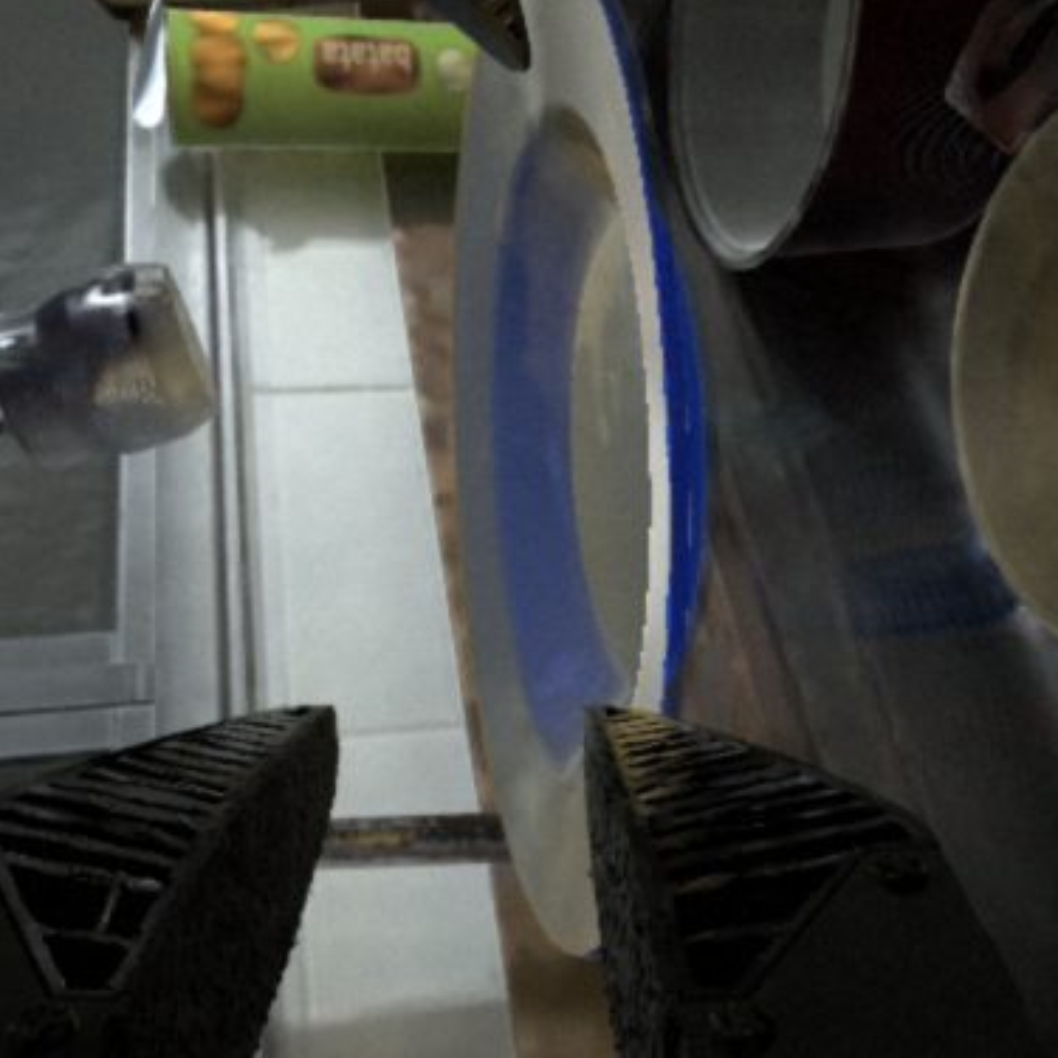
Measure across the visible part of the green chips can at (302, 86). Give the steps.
Real size ≈ 7.4 cm
Edge pixels: (296, 149), (309, 17)
Apparent size = sqrt((309 - 296)^2 + (149 - 17)^2) = 133 px
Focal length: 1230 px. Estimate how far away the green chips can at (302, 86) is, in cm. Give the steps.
Distance from the camera = focal length * real size / apparent size = 1230 * 7.4 / 133 = 68.4 cm
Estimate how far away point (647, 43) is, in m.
0.634
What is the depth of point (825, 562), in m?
0.505
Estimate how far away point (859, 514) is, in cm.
52.2
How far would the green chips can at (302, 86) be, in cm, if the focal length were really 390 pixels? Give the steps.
Distance from the camera = focal length * real size / apparent size = 390 * 7.4 / 133 = 21.7 cm
